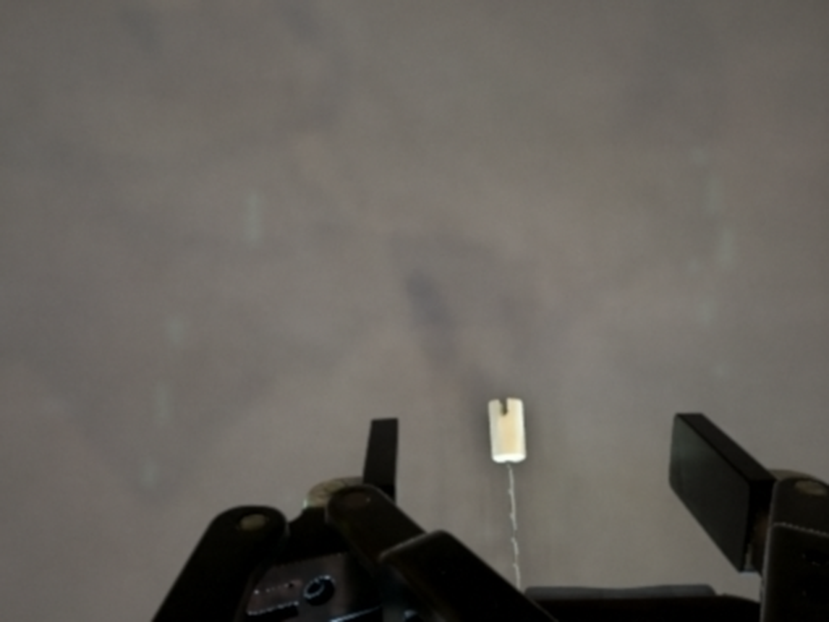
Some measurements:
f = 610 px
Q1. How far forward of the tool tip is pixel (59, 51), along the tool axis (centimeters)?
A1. To be level with pixel (59, 51), the gripper must still advance 20.1 cm.

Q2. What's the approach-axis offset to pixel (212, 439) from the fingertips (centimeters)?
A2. The forward distance from the fingertips along the gripper's pointing direction to pixel (212, 439) is 8.0 cm.

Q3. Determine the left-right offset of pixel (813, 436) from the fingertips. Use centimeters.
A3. Taken left-right from the claw, pixel (813, 436) is located 13.7 cm right.

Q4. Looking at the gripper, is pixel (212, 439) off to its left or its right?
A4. To line up with pixel (212, 439), the gripper must shift left.

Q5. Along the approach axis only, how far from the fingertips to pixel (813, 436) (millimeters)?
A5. Along the tool axis, pixel (813, 436) sits beyond the tool tip by 80 mm.

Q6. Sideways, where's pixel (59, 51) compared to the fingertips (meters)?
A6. Seen from the wrist camera, pixel (59, 51) is offset from the fingertips by 0.222 m left.

